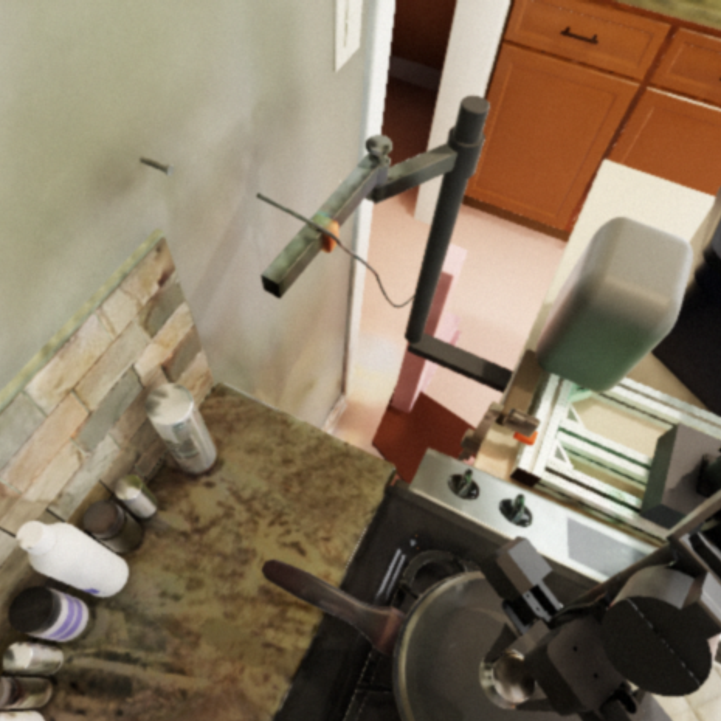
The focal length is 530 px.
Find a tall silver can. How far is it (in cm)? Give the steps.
Pixel: (169, 402)
Edge pixels: (161, 438), (201, 418)
Size in the image = sqrt((201 - 161)**2 + (438 - 418)**2) = 45 px
True size ~ 5.1 cm
Depth = focal length * true size / size in the image = 530 * 5.1 / 45 = 60.1 cm
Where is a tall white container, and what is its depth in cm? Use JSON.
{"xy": [104, 569], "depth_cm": 58.5}
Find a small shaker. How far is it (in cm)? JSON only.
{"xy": [44, 664], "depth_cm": 56.8}
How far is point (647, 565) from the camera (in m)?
0.388
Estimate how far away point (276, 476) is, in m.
0.723
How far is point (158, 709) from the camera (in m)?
0.589
